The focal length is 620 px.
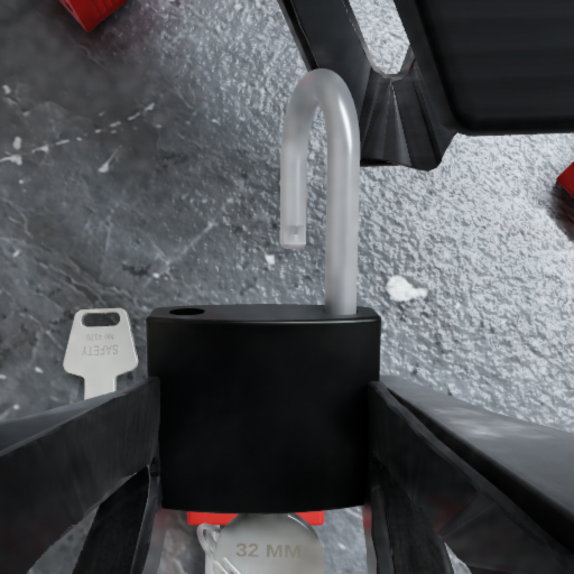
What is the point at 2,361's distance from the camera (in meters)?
0.202

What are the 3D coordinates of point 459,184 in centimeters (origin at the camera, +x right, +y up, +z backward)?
(5.9, 3.5, -21.3)

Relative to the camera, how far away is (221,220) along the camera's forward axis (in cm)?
21.1

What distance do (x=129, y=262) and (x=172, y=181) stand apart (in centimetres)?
3.2

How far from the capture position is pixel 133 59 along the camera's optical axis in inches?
8.77

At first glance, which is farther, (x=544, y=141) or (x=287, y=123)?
(x=544, y=141)

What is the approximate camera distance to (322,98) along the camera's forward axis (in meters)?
0.086

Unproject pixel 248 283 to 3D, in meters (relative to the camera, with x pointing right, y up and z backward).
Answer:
(-0.013, 0.001, -0.207)

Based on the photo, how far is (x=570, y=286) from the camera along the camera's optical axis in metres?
0.206

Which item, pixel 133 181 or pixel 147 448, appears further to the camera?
pixel 133 181

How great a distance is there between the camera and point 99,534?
80 mm

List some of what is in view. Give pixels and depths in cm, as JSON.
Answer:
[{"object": "black padlock", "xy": [275, 387], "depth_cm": 8.3}]

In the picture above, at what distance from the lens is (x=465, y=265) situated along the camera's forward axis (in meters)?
0.208

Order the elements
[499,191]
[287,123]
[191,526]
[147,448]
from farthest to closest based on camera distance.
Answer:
[499,191] > [191,526] > [287,123] > [147,448]

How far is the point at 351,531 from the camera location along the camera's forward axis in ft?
0.628

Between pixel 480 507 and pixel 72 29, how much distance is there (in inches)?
9.12

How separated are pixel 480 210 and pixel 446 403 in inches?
6.15
